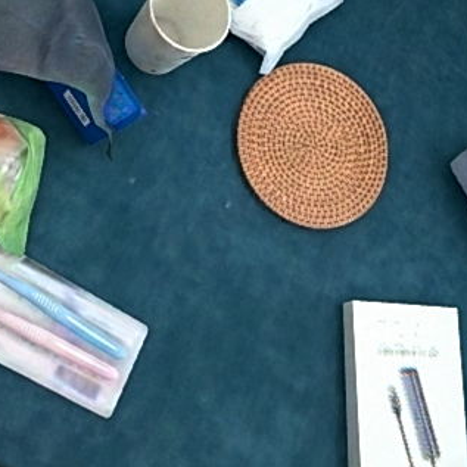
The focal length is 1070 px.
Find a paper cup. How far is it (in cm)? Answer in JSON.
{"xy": [201, 13], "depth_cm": 92.5}
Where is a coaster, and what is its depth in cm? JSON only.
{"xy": [298, 156], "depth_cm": 97.6}
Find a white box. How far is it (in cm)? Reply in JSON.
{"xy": [419, 413], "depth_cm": 95.3}
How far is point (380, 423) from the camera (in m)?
0.940
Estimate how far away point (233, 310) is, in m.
0.937
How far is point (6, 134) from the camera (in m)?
0.860
